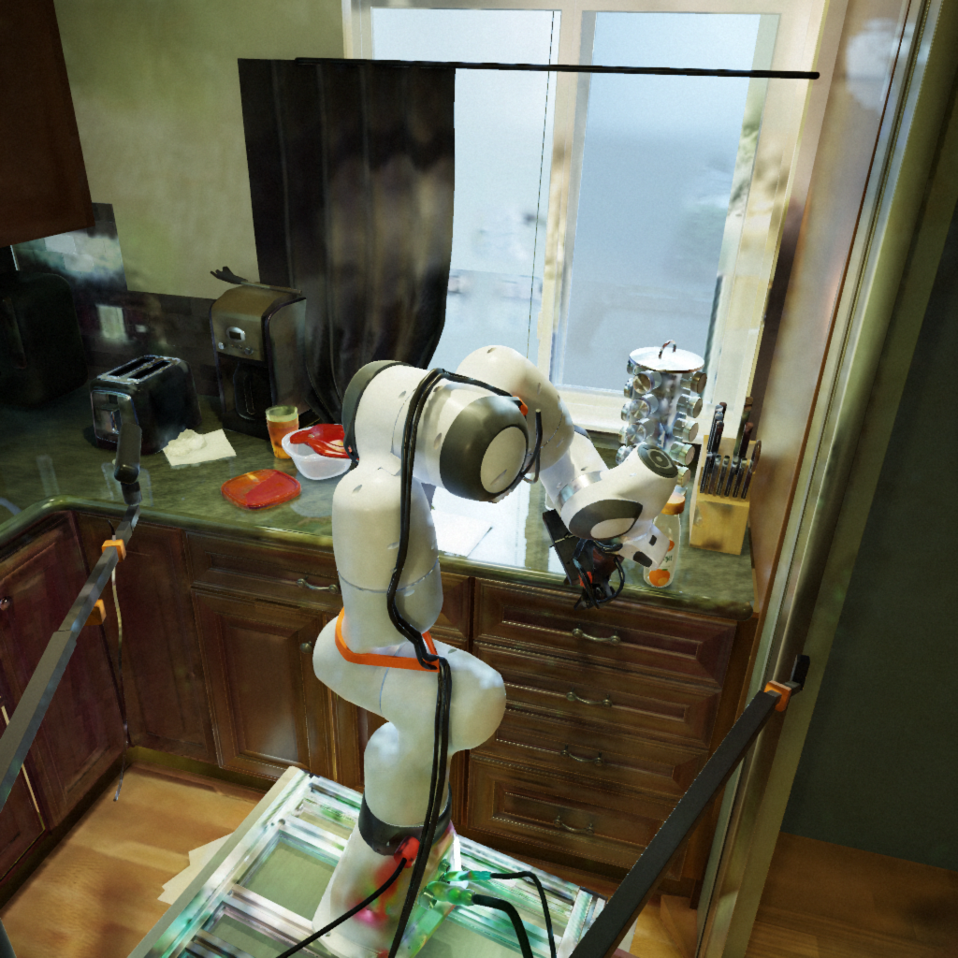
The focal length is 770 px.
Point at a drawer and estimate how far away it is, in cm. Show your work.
Position in the image: (553, 612)
Endpoints: (474, 611), (730, 654)
Size in the image = √((730 - 474)² + (654 - 611)²) = 260 px
Physical size ≈ 51.6 cm
Distance = focal length × physical size / size in the image = 770 × 51.6 / 260 = 152.8 cm
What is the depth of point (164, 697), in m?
2.02
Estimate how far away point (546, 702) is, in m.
1.68
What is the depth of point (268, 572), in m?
1.73
